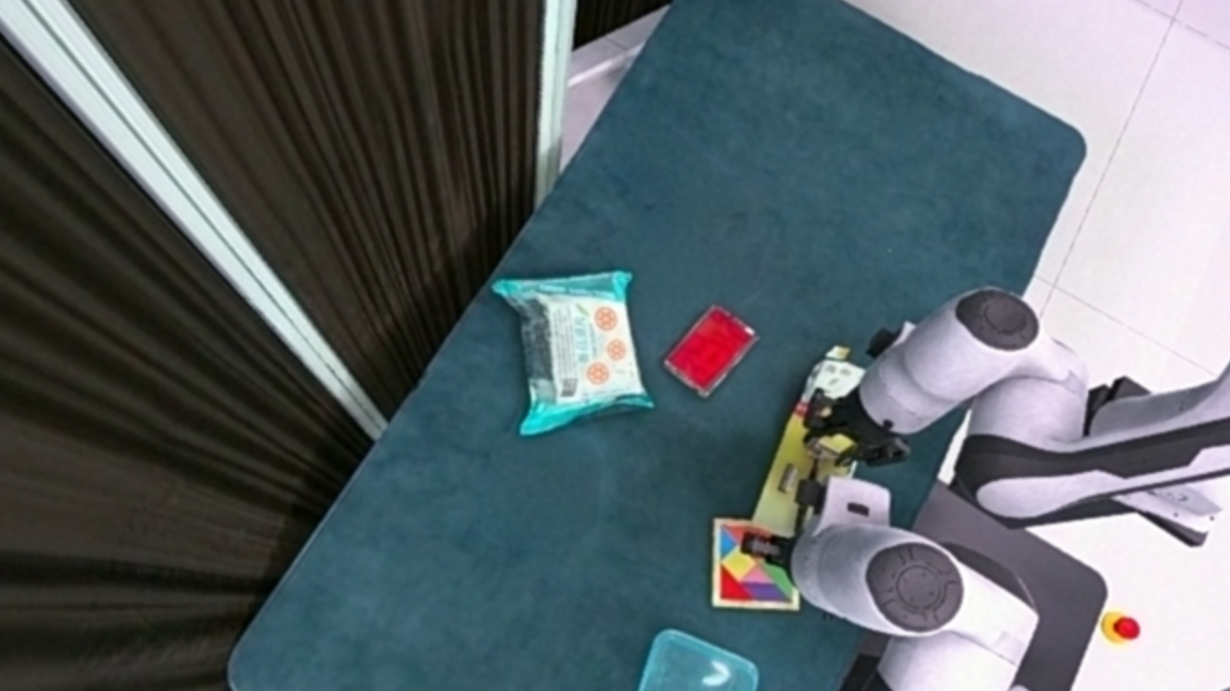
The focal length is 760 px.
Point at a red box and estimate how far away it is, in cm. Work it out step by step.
Pixel: (724, 350)
Edge pixels: (684, 380), (737, 319)
Apparent size = √((737 - 684)² + (380 - 319)²) = 81 px
Real size ≈ 12.4 cm
Distance from the camera = focal length · real size / apparent size = 760 · 12.4 / 81 = 116.3 cm
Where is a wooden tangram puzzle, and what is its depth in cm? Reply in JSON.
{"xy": [715, 546], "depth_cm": 104.5}
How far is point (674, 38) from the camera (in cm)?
123.2
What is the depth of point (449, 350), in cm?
108.6
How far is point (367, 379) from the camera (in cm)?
132.6
